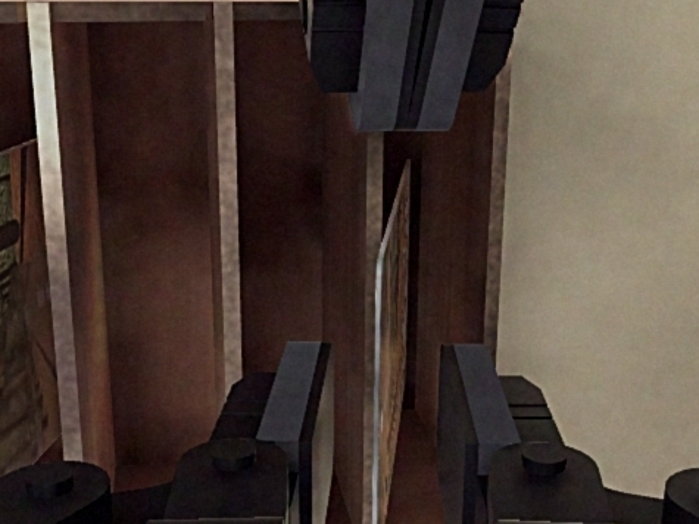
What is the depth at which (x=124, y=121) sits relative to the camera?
20.3 cm

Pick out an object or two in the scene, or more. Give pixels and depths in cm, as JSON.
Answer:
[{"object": "card", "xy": [384, 398], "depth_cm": 17.0}]

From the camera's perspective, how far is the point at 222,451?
4.48 inches

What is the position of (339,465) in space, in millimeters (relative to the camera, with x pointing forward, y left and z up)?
(212, 2, -42)

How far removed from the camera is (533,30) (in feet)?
0.853

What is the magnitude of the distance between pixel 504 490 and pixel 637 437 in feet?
0.666

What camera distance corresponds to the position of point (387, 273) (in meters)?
0.165

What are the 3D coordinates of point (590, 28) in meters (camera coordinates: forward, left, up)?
(0.262, -0.061, 0.059)

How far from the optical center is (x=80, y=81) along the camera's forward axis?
7.00 inches

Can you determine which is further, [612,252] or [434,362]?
[612,252]

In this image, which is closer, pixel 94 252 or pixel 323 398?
pixel 323 398

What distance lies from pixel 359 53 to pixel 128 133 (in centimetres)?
7.6

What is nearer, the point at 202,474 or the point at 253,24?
the point at 202,474

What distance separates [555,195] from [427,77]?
0.140 metres

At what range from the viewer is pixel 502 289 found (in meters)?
0.278

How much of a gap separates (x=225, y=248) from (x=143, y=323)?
0.062 metres

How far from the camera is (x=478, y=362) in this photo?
0.146 m

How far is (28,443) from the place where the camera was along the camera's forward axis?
179mm
